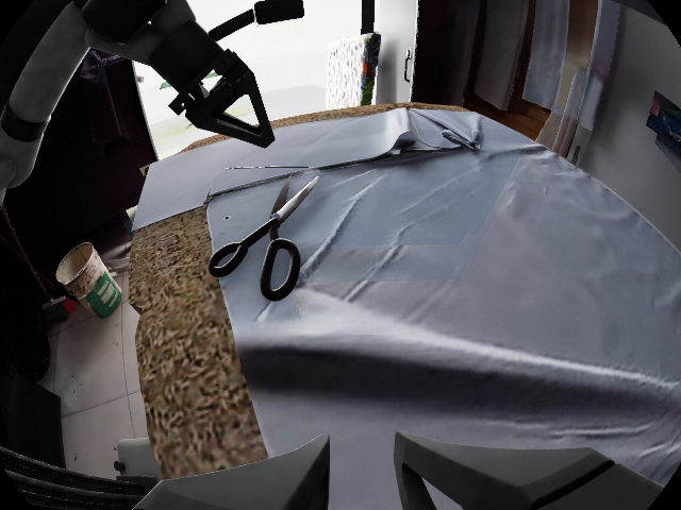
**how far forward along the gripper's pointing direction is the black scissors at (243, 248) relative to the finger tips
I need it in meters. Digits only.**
0.221

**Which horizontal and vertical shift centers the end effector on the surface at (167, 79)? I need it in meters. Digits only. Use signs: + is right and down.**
-0.156, -0.231

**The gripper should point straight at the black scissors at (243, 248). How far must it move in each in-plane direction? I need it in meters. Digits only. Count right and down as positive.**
-0.126, -0.108

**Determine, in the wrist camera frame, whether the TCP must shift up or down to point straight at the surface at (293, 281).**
up

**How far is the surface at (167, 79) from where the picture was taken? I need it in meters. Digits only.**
0.168

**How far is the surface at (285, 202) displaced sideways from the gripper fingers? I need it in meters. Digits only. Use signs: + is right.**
-0.088

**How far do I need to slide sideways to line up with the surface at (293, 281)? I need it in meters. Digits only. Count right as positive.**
-0.058

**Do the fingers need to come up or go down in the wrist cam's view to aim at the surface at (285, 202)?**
up

